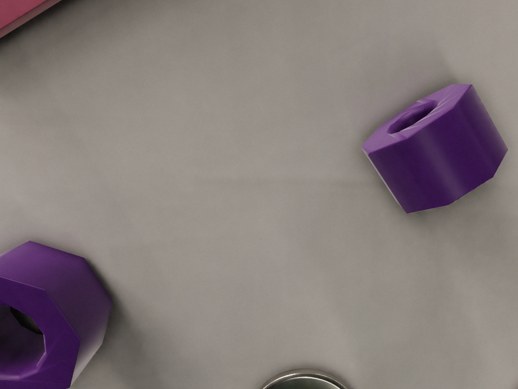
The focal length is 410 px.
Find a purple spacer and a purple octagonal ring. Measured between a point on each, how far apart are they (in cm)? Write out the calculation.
Purple spacer: pixel (440, 165), depth: about 8.6 cm
Purple octagonal ring: pixel (44, 359), depth: about 10.9 cm
Gap in the image plane: about 11.0 cm
Depth gap = 10.9 - 8.6 = 2.3 cm
Straight-line distance = sqrt(gap in the image plane^2 + depth gap^2) = sqrt(11.0^2 + 2.3^2) = 11.2 cm
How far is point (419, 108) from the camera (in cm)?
10.1
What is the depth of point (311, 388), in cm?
13.1
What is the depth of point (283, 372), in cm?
13.2
